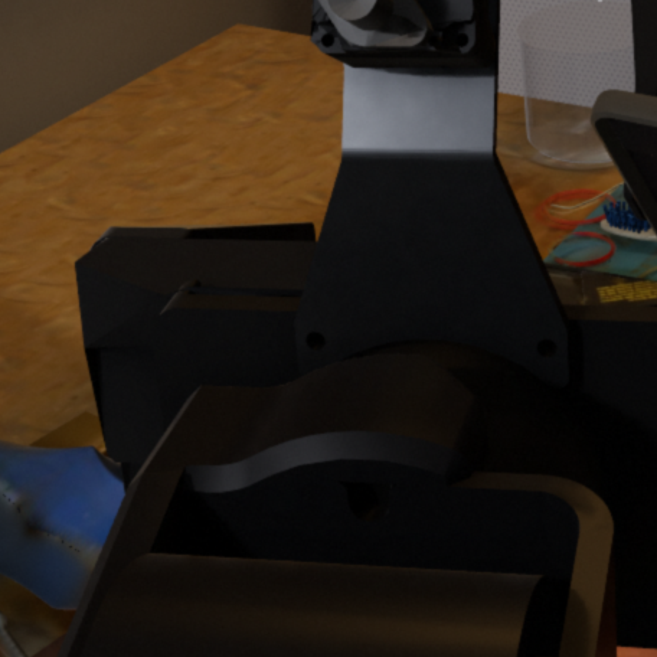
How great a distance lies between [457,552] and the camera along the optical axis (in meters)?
0.280

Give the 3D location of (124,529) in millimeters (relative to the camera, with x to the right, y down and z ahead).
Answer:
(-30, 29, 279)

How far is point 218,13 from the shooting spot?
115.7cm

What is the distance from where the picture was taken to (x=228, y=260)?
1.151 ft

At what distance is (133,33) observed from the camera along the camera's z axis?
110.1cm

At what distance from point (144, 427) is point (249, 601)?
4.82 inches

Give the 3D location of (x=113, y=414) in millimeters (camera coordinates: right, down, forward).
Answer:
(-42, 17, 372)

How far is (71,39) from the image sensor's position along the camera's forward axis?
1.062 meters

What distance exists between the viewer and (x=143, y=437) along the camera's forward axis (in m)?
0.373

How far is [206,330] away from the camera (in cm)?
33.3

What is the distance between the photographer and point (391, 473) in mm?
277

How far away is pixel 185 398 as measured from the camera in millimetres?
340

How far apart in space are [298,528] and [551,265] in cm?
57.7

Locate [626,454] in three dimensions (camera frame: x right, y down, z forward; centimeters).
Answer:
(5.1, 2.2, 32.3)
